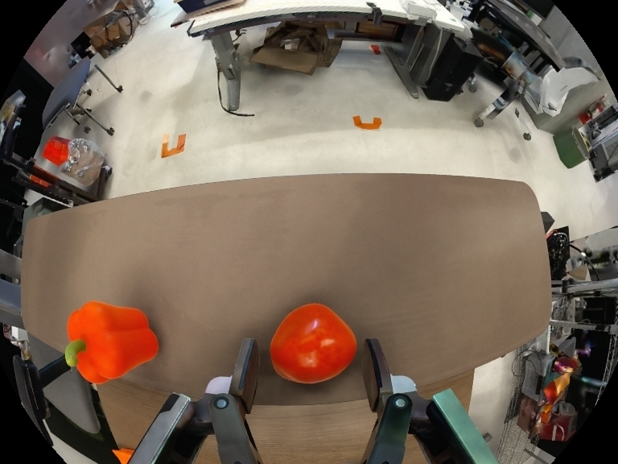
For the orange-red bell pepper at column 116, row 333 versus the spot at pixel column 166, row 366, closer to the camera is the orange-red bell pepper at column 116, row 333.
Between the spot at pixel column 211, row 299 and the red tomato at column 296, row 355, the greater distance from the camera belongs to the spot at pixel column 211, row 299.
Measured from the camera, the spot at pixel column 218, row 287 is 0.134 m away.
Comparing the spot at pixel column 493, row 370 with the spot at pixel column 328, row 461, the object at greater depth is the spot at pixel column 493, row 370.
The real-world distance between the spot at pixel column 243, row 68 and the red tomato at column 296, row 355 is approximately 1.629 m.
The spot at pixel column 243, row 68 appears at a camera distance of 1.198 m.
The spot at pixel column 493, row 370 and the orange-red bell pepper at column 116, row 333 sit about 1.580 m from each other.
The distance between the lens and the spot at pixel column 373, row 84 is 1.176 m.
